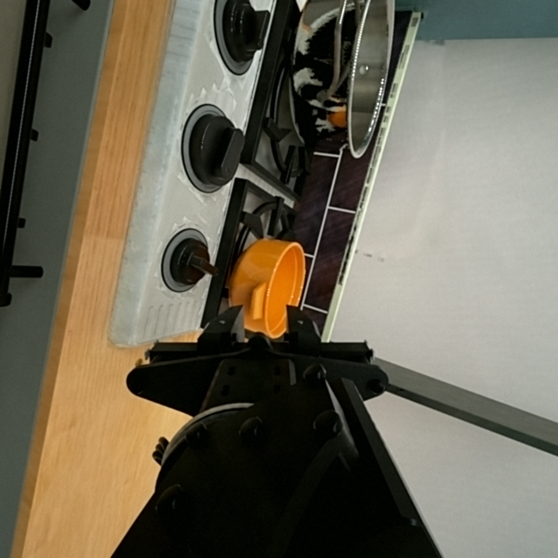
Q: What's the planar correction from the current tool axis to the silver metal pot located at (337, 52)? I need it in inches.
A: Right: 2.0 inches, up: 7.1 inches.
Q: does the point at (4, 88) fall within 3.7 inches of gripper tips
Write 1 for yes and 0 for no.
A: 0
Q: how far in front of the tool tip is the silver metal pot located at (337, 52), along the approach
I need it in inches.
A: 2.6 inches.
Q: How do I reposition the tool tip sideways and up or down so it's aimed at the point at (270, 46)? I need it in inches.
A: Right: 0.1 inches, up: 7.9 inches.
